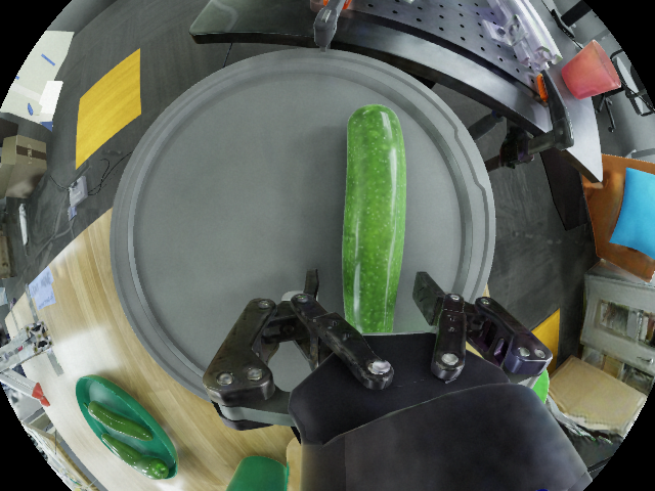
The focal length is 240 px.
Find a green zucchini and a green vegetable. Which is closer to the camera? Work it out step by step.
Green zucchini: at (379, 194), depth ≈ 14.0 cm
Green vegetable: at (161, 465), depth ≈ 17.2 cm
Comparison: 14.0 < 17.2
Closer to the camera: green zucchini
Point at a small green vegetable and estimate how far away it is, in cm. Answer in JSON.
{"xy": [144, 434], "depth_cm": 17.3}
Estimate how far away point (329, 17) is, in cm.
12.9
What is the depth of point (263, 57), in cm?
16.5
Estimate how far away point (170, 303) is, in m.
0.182
